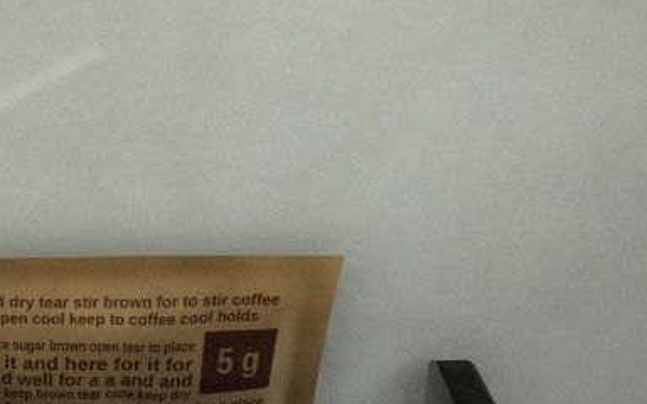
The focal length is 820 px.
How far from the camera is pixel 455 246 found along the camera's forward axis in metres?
0.142

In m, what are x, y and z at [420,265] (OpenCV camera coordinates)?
(0.016, 0.010, 0.143)

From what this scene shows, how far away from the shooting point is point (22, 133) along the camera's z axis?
0.124 metres

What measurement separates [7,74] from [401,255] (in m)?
0.070

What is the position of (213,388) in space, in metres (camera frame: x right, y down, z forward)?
(-0.018, 0.031, 0.138)

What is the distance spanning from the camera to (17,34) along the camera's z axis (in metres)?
0.118

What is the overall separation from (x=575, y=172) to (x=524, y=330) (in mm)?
29

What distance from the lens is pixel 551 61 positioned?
0.434 ft

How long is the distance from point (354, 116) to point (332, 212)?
17 millimetres

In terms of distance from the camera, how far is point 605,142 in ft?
0.456

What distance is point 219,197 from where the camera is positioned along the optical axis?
5.23 inches

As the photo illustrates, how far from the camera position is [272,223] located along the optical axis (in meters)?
0.136

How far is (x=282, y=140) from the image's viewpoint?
5.14 inches

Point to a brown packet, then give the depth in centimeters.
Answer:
(128, 359), 13.4 centimeters

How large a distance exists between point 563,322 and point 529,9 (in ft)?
0.181
